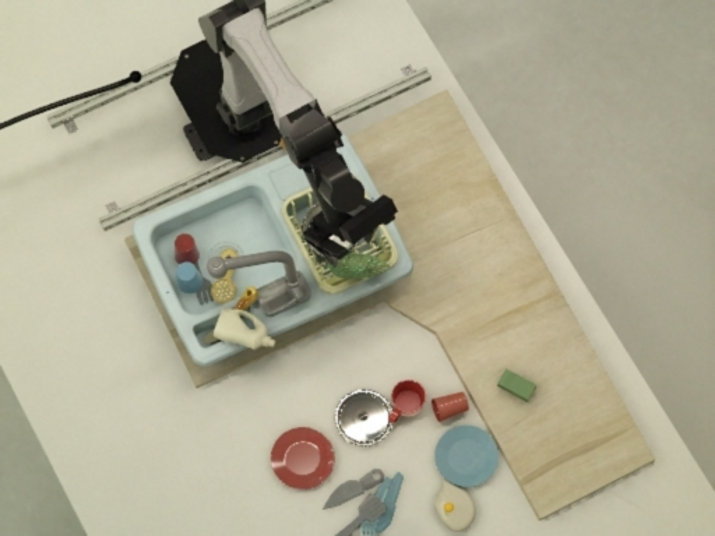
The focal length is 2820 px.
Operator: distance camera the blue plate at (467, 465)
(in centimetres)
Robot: 462
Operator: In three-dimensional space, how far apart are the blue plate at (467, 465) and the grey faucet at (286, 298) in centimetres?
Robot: 40
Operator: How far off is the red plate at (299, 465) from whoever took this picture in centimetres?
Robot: 462
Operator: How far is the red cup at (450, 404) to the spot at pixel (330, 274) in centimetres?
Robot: 29
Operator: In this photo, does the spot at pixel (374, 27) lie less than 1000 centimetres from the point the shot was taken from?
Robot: Yes
